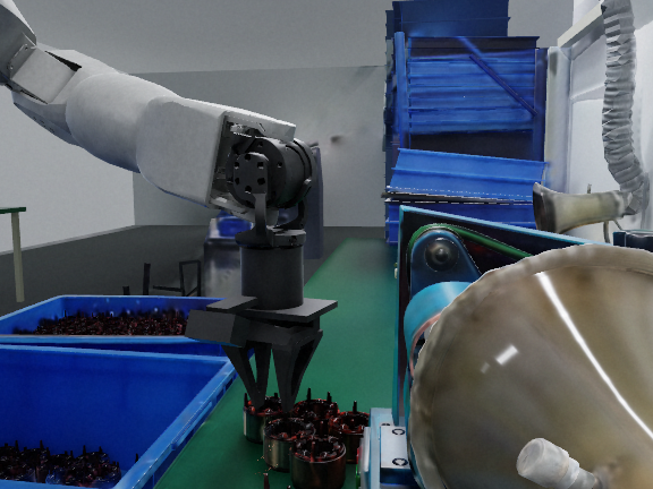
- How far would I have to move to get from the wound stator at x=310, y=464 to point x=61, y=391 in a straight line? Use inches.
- Around 20.1 in.
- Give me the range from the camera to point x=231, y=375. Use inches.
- I'd estimate 31.3 in.
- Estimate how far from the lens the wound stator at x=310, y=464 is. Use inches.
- Maybe 20.1 in.
